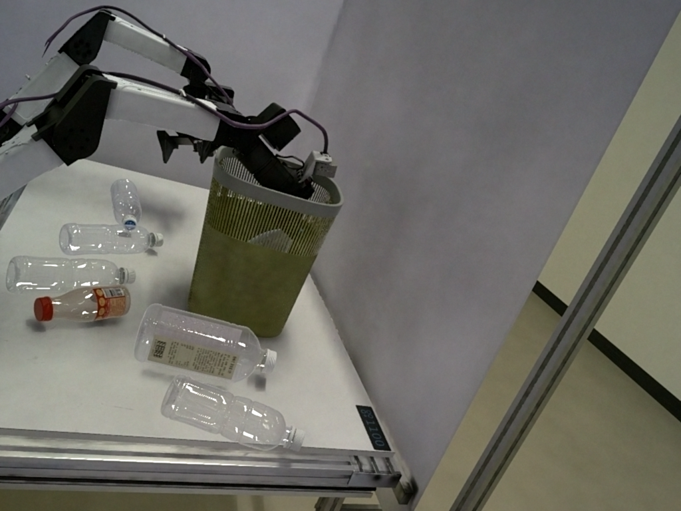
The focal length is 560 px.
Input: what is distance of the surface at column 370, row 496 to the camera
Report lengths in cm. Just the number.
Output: 92.8
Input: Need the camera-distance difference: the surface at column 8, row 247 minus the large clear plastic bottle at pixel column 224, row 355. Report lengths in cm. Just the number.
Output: 16.6
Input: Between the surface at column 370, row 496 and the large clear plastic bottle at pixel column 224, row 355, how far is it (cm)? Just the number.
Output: 33.7
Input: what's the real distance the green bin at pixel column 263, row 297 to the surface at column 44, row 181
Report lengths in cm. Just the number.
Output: 73.8
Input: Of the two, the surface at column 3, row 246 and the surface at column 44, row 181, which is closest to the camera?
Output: surface at column 3, row 246
